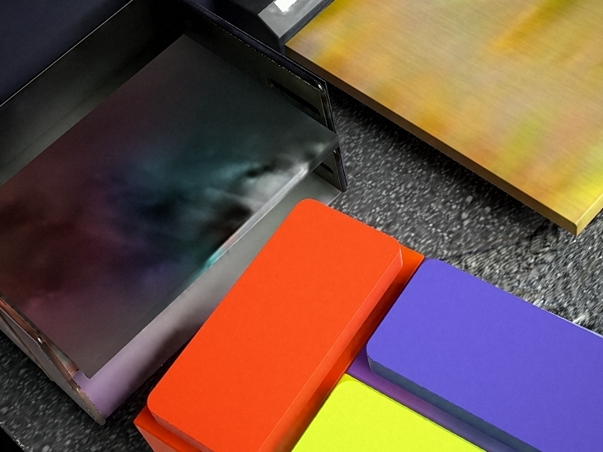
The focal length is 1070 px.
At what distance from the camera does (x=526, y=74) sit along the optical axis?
86.3 cm

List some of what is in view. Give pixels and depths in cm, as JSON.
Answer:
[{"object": "dark rectangular panel", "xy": [133, 177], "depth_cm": 81.6}, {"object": "orange-red block", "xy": [305, 303], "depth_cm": 66.4}]

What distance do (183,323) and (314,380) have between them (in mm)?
224

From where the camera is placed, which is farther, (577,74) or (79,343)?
(577,74)

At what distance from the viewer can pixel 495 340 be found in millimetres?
629

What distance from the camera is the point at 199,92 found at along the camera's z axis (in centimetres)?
85.5

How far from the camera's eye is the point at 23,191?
0.826m

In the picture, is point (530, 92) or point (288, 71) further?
point (530, 92)

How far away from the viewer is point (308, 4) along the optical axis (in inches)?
36.54

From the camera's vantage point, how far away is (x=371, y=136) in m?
0.919

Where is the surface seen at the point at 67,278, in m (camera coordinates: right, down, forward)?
(-0.169, 0.038, 0.774)

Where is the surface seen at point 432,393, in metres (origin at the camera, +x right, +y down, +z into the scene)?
(0.076, 0.097, 0.619)

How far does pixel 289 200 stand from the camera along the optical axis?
0.891 meters

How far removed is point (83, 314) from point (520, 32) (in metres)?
0.426

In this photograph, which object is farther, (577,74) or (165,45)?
(165,45)

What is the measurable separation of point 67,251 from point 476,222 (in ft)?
1.052

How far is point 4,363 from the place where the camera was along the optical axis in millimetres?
852

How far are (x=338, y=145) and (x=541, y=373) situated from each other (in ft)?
0.894
